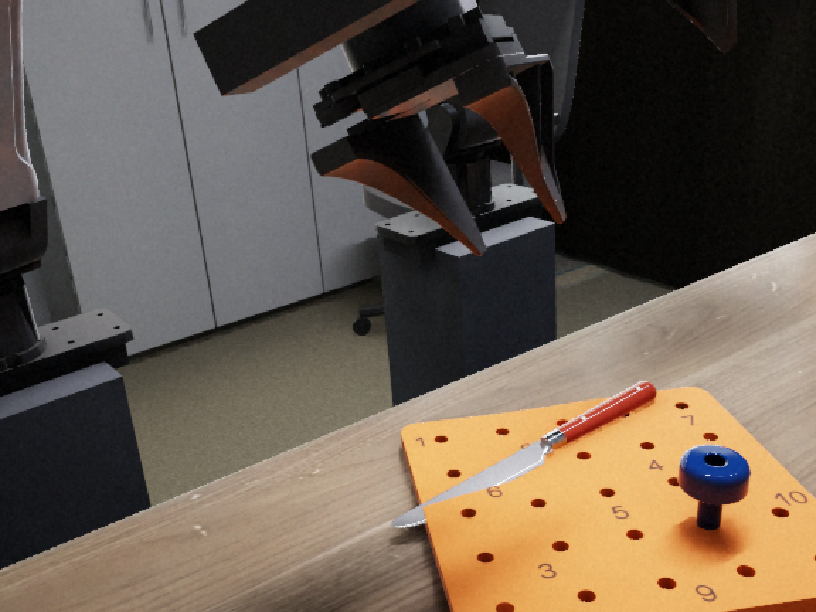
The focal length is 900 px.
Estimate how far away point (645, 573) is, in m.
0.441
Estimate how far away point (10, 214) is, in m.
0.670
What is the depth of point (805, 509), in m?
0.476
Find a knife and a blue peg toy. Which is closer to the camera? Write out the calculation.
Knife: at (581, 428), depth ≈ 55.9 cm
Blue peg toy: at (704, 466), depth ≈ 45.1 cm
Comparison: 45.1 < 55.9
Answer: blue peg toy
